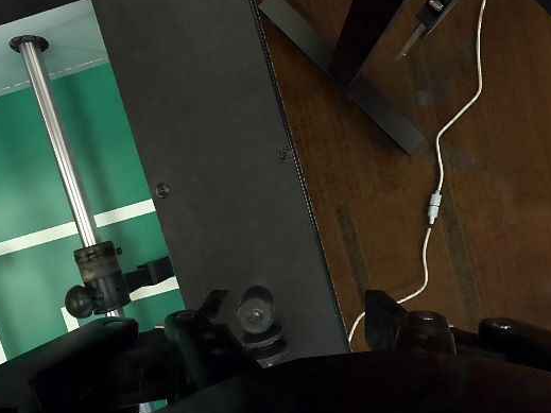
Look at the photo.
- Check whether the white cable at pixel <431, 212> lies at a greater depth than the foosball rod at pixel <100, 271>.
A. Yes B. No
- A.
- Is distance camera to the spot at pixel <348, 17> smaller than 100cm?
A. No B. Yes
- B.
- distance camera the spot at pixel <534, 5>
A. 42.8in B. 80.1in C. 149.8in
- A.
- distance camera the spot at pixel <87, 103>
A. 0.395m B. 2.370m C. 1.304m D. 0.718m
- A.
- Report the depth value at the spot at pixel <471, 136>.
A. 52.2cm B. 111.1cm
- B.
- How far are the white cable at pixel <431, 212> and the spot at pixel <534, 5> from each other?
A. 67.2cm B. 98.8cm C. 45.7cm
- A.
